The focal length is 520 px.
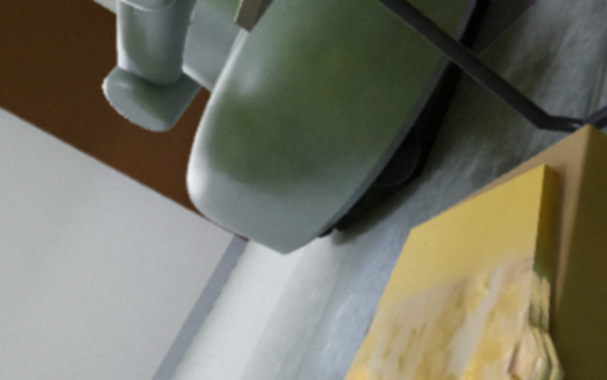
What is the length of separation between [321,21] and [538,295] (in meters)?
0.427

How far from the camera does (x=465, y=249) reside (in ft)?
0.695

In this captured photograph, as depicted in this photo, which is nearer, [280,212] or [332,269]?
[280,212]

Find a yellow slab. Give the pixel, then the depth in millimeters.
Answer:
(465, 343), 174 millimeters

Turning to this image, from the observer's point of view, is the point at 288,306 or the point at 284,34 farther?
the point at 288,306

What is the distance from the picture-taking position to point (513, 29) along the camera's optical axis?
2.007 feet

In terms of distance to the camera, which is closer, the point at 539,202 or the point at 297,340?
the point at 539,202

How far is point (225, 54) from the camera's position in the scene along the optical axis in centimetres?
71.3

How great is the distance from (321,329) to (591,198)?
0.554m

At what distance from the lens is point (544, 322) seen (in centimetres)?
15.0

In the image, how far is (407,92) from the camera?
543 mm

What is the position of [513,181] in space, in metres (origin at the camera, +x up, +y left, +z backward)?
(0.003, -0.086, -0.203)

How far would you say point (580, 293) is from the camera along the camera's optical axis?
15.6 centimetres

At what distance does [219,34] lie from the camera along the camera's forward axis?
69.3 cm

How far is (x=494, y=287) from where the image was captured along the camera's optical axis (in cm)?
17.5

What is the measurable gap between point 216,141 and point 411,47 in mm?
241

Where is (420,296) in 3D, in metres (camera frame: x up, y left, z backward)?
(-0.048, -0.053, -0.229)

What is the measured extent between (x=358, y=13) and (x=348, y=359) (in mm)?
356
